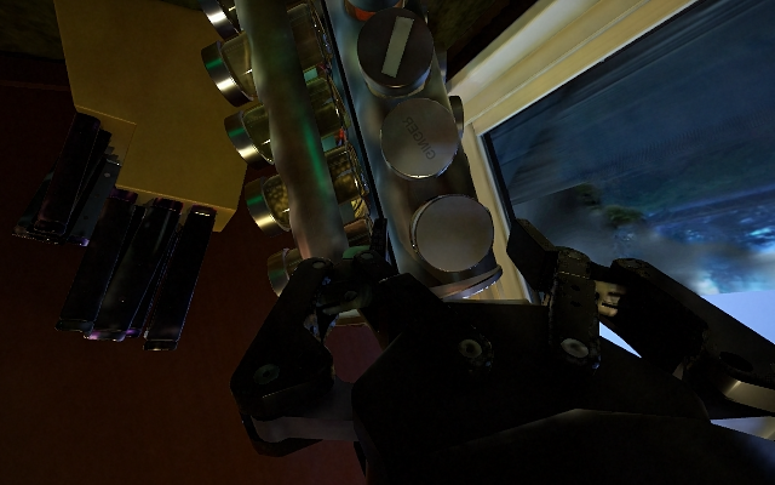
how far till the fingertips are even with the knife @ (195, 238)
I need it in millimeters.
76
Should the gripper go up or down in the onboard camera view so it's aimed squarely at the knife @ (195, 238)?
down
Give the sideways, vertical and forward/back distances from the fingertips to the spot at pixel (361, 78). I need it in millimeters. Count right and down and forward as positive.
[-51, -76, 84]
